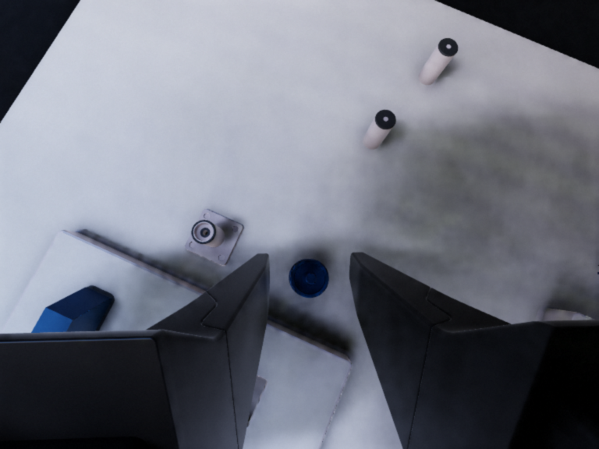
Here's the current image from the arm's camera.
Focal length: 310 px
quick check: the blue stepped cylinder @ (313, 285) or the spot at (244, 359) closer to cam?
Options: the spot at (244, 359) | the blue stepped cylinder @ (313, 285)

the spot at (244, 359)

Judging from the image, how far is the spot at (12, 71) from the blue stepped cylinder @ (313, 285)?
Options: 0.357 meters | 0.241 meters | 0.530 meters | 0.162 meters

0.162 meters

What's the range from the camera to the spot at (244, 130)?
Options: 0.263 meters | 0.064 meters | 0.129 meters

0.129 meters

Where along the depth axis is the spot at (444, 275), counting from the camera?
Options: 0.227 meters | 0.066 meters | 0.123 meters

0.123 meters

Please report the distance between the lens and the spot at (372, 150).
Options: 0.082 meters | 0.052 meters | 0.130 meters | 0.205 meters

0.130 meters

